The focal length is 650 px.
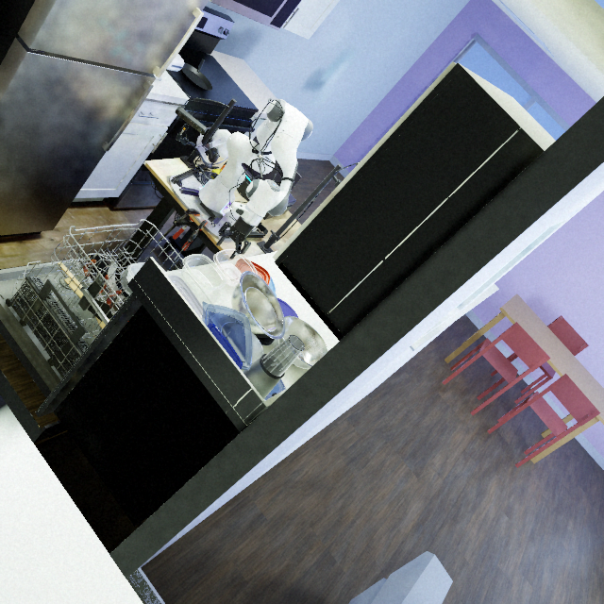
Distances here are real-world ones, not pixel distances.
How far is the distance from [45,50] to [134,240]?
1126 millimetres

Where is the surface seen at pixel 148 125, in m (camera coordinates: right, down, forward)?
(-0.862, -0.995, 3.661)

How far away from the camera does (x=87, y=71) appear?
268.8 cm

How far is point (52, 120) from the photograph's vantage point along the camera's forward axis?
278.7 centimetres

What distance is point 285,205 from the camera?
2691 millimetres

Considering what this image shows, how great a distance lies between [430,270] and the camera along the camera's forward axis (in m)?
1.770

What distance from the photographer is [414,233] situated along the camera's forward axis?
5.828 ft

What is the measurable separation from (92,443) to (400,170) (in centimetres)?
166.7

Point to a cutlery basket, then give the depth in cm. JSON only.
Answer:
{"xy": [57, 314], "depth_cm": 265.7}

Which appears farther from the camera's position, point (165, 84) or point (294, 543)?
point (165, 84)

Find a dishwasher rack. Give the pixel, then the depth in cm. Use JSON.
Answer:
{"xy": [94, 289], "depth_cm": 254.3}

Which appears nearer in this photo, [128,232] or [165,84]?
[165,84]

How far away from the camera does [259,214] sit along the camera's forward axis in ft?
8.505

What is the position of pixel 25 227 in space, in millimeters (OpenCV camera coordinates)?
(-1406, -376, 3307)

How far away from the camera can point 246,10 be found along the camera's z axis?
381.9 centimetres

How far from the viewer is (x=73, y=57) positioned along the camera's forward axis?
2.569 m

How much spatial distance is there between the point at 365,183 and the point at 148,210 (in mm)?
2890

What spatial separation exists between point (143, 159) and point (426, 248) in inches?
102.06
